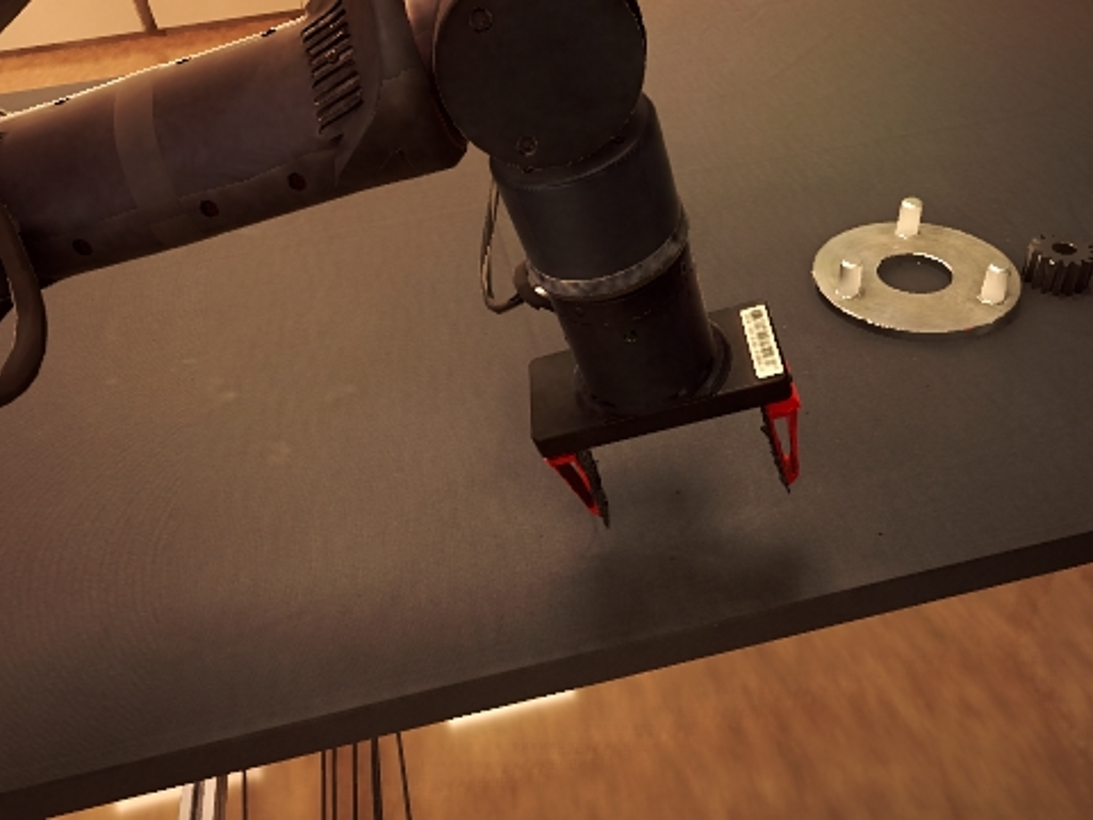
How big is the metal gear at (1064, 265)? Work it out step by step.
Real size ≈ 4.5 cm
Opposite edges: (1027, 253), (1092, 275)
Size in the image = √((1092 − 1027)² + (275 − 253)²) = 69 px
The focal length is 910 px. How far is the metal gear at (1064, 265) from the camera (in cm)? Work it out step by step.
Depth = focal length × real size / size in the image = 910 × 4.5 / 69 = 59.3 cm
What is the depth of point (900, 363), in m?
0.57
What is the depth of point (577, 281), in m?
0.32
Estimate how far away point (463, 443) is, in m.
0.55
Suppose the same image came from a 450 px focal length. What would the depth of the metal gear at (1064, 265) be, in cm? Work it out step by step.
Depth = focal length × real size / size in the image = 450 × 4.5 / 69 = 29.3 cm
